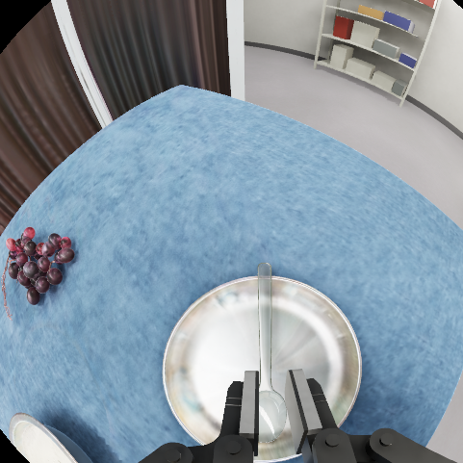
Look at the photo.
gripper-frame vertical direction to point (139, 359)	down
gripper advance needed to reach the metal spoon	23 mm
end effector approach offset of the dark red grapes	58 mm
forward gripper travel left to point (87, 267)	91 mm
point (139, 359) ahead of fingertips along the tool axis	48 mm
